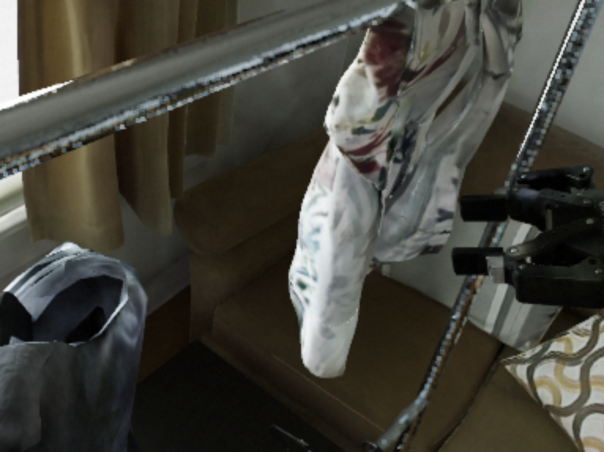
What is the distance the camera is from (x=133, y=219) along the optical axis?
6.397 feet

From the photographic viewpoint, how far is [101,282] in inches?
13.04

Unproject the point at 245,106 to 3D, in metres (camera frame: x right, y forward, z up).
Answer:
(-0.178, 2.140, 0.377)

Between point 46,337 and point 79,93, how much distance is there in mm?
158

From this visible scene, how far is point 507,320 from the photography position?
1797 mm

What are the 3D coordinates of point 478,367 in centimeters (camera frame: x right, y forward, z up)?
(45.4, 172.5, -36.5)

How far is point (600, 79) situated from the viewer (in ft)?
6.652

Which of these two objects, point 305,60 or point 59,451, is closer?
point 59,451

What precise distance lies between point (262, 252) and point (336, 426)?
50.4cm

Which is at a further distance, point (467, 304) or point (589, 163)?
point (589, 163)

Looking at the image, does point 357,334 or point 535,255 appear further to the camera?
point 357,334

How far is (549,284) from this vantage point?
44.5cm

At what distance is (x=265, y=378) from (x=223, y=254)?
342 mm

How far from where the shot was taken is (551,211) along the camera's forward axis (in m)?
0.501

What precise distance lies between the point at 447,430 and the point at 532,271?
1.215 meters

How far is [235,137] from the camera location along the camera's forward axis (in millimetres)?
2190

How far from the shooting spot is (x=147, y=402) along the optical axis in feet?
4.960
